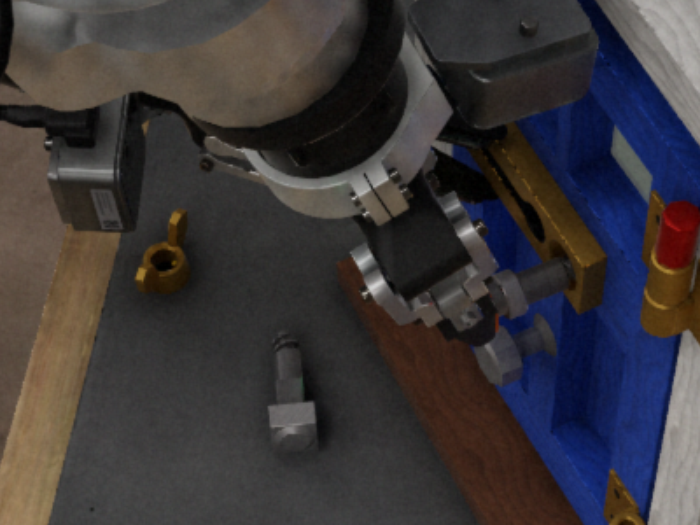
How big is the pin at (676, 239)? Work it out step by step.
Physical size ~ 2.3 cm
Edge pixels: (671, 269), (685, 199)
Apparent size = sqrt((685 - 671)**2 + (269 - 199)**2) = 71 px
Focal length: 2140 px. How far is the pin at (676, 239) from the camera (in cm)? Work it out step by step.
Depth = focal length * physical size / apparent size = 2140 * 2.3 / 71 = 69.3 cm
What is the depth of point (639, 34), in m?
0.645
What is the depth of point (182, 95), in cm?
54.5
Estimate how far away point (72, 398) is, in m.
0.960
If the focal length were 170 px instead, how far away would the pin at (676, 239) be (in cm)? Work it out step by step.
Depth = focal length * physical size / apparent size = 170 * 2.3 / 71 = 5.5 cm
